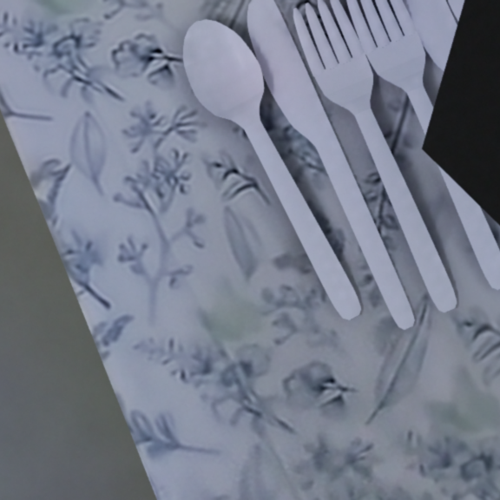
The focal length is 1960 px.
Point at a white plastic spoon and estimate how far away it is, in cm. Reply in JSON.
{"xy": [221, 82], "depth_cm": 90.3}
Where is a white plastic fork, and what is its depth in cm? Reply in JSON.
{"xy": [385, 59], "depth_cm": 90.0}
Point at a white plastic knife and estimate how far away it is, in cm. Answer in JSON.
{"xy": [271, 47], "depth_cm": 90.5}
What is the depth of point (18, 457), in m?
1.641
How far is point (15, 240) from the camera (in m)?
1.677
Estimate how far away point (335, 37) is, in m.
0.902
